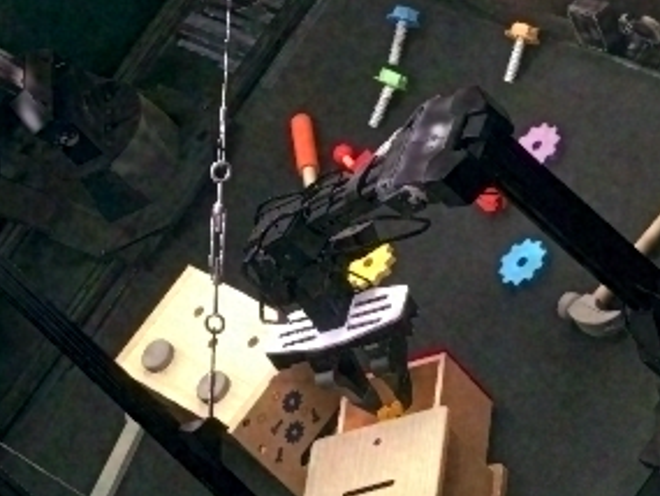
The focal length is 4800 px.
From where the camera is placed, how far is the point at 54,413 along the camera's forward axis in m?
4.912

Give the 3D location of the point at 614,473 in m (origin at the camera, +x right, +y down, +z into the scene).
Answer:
(0.262, 0.208, 4.409)

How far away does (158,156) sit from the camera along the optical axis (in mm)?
4950

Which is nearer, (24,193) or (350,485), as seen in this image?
(350,485)

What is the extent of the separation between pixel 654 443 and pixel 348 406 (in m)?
0.317

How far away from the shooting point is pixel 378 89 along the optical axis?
4.915 m

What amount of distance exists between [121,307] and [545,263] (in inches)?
21.06

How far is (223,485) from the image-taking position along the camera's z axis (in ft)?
12.409

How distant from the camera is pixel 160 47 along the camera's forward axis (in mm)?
5158

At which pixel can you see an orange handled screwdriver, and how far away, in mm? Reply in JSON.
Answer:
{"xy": [299, 124], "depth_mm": 4920}

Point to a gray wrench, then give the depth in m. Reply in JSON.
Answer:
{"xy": [133, 441], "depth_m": 4.801}

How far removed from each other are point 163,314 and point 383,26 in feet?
1.496

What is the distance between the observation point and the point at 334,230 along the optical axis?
4.265 metres

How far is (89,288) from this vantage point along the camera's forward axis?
496.4 centimetres

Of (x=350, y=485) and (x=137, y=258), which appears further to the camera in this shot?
(x=137, y=258)

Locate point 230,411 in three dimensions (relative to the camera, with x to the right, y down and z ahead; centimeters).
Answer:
(-9.5, 15.5, 455.9)

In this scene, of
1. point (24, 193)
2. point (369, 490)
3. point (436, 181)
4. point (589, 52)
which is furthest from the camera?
point (24, 193)

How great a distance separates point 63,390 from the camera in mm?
4924

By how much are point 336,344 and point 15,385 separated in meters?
0.631

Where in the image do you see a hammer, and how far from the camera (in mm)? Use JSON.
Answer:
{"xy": [587, 304], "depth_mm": 4521}
